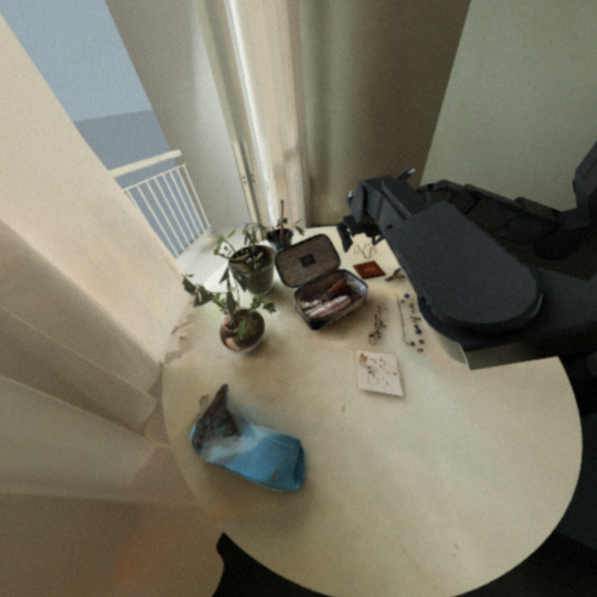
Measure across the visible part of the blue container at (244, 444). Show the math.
Actual span ≈ 20.7 cm
Edges: (204, 413), (299, 486)
Apparent span = √((299 − 204)² + (486 − 413)²) = 120 px
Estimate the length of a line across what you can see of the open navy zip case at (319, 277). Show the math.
Actual span ≈ 24.5 cm
Edges: (298, 241), (342, 316)
Apparent span = √((342 − 298)² + (316 − 241)²) = 87 px
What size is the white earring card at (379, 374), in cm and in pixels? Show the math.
Actual span ≈ 8.1 cm
Edges: (377, 391), (382, 353)
Apparent span = √((382 − 377)² + (391 − 353)²) = 38 px
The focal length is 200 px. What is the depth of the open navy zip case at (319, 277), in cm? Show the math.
Distance = focal length × actual span / apparent span = 200 × 24.5 / 87 = 56.3 cm
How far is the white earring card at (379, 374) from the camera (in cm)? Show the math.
Distance = focal length × actual span / apparent span = 200 × 8.1 / 38 = 42.6 cm
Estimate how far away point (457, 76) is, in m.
1.437
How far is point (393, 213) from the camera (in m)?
0.338
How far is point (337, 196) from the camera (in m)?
2.118
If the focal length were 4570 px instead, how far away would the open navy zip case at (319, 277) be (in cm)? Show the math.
Distance = focal length × actual span / apparent span = 4570 × 24.5 / 87 = 1287.0 cm
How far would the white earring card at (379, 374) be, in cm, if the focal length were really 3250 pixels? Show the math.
Distance = focal length × actual span / apparent span = 3250 × 8.1 / 38 = 692.8 cm
